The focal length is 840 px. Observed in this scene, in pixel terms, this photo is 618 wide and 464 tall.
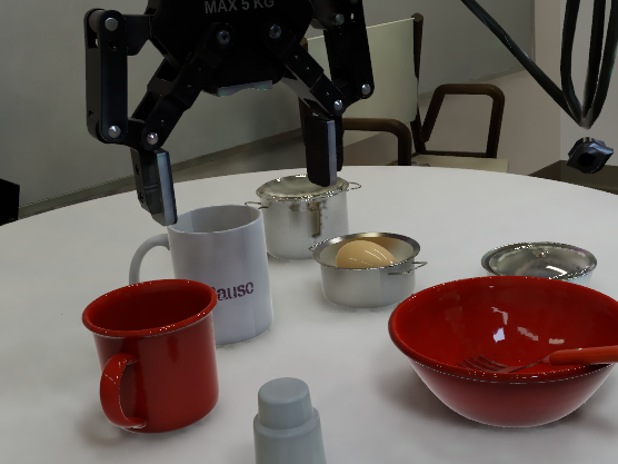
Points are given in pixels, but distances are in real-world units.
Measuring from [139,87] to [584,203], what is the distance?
1.29 m

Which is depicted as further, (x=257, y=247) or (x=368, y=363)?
(x=257, y=247)

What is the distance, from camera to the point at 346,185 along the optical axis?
0.89 metres

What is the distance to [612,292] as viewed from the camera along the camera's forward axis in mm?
726

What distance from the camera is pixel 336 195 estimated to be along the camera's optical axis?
85.9 cm

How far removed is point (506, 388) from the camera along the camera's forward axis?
49.8cm

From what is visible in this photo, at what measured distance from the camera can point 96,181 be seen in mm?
1946

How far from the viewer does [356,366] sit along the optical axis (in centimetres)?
63.9

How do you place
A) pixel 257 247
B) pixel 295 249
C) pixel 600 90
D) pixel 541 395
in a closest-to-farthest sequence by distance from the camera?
pixel 600 90
pixel 541 395
pixel 257 247
pixel 295 249

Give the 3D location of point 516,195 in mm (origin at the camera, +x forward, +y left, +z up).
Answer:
(1023, -256, 45)

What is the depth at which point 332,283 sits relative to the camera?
2.436ft

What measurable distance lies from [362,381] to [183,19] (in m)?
0.33

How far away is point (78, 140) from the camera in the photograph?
1897mm

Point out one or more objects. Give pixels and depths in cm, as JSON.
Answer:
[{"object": "red container", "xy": [151, 359], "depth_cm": 54.8}, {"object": "silver lid", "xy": [546, 260], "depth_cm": 71.6}, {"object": "silver pot", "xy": [354, 290], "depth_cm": 73.2}]

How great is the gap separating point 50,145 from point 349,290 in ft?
4.24

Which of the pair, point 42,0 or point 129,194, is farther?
point 42,0

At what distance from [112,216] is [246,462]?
0.62 meters

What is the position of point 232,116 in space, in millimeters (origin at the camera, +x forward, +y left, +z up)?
(2212, 200, 305)
